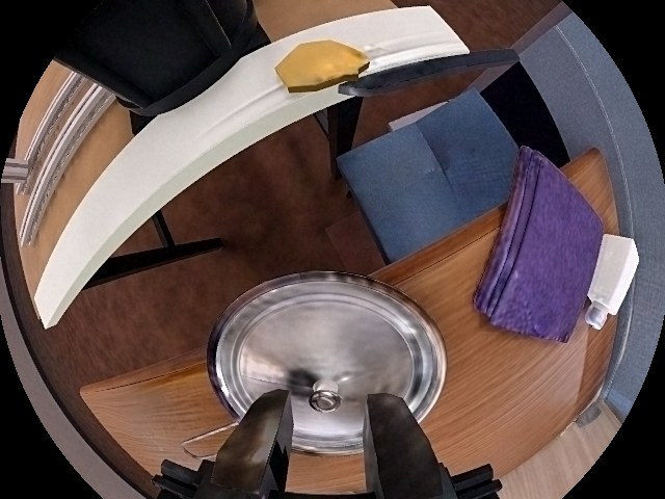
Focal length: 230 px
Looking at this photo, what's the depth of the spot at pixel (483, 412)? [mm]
Approximately 118 millimeters.
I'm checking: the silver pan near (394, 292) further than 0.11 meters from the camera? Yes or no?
No.
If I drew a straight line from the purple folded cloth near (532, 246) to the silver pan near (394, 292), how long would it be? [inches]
Approximately 3.4 inches.
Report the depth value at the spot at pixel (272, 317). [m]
Approximately 0.089 meters.
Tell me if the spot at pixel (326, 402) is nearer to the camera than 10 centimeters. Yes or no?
Yes.
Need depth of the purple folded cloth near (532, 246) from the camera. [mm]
Approximately 92 millimeters.
